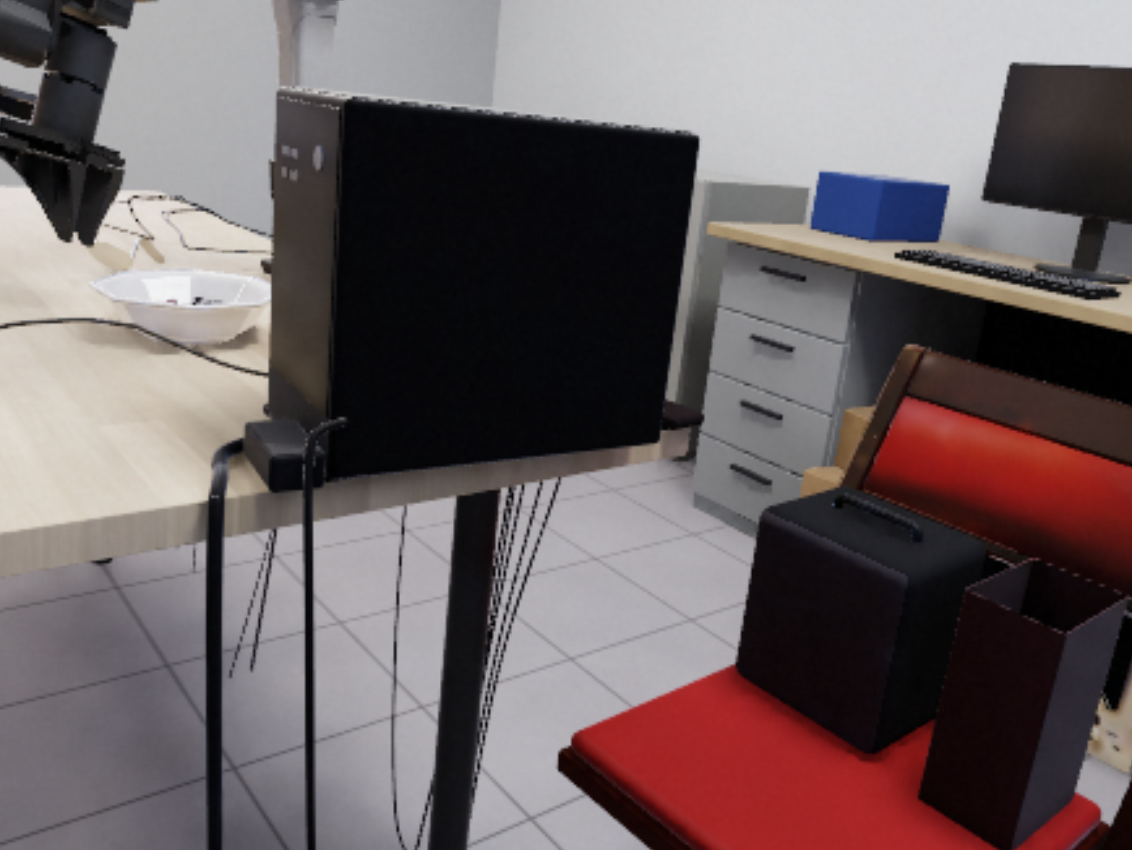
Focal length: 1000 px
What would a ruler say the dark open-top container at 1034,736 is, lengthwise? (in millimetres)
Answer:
241 millimetres
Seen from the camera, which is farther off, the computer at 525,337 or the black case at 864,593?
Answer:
the black case
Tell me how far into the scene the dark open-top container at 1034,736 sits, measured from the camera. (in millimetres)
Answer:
795 millimetres
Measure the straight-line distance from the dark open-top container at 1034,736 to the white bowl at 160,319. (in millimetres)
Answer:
832 millimetres
